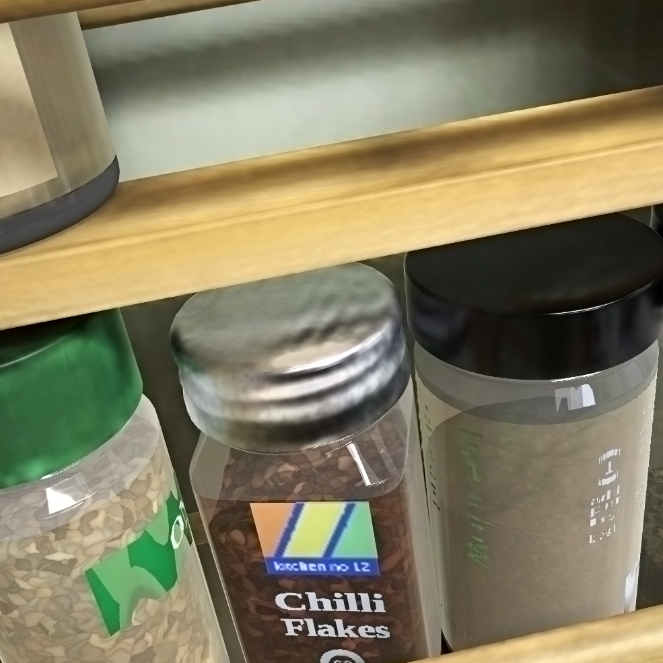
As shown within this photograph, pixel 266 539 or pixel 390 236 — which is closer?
pixel 390 236

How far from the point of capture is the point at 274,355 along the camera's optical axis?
0.127 meters

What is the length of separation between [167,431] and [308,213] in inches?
4.53

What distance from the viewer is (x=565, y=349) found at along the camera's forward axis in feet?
0.420

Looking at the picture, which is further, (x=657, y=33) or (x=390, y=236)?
(x=657, y=33)

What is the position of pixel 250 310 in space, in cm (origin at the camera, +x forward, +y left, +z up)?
(14.2, 1.5, 0.4)

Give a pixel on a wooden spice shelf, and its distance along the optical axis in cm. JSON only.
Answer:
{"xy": [360, 183], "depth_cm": 11.7}

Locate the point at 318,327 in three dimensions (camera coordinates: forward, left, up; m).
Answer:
(0.133, 0.002, 0.001)

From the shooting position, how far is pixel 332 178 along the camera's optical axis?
0.397ft

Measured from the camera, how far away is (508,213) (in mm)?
117

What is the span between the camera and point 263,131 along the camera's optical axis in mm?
175

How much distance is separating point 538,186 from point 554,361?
0.101ft

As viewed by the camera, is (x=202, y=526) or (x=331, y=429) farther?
(x=202, y=526)

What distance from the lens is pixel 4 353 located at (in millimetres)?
121

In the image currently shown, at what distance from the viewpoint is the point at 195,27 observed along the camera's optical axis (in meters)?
0.162

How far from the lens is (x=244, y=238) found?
0.113 meters

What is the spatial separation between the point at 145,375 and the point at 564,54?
12.9cm

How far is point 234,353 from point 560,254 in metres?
0.062
